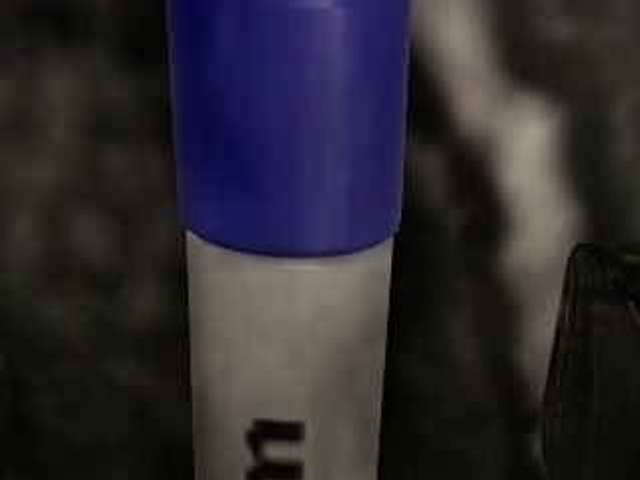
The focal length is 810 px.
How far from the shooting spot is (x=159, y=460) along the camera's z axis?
3.95 inches

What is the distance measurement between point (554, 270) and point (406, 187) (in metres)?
0.017

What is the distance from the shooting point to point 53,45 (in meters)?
0.085

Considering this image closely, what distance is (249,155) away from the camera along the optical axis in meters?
0.064

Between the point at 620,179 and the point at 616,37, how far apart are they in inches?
0.53

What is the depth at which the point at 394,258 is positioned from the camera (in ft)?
0.284

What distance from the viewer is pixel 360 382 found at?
7.4cm

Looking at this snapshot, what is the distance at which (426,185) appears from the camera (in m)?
0.083

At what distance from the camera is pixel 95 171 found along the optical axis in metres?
0.089

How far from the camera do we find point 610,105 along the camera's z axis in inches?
3.07

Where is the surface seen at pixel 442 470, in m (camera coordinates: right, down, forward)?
(0.014, 0.027, 0.094)

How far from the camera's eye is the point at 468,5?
0.253 ft

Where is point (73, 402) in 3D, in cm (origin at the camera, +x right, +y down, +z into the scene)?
(-3.1, 2.0, 10.0)

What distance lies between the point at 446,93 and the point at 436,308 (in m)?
0.023

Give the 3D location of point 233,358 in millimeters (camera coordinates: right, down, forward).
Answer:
(-8, 11, 72)

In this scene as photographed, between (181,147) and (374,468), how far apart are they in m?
0.038

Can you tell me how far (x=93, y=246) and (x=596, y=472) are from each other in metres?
0.059
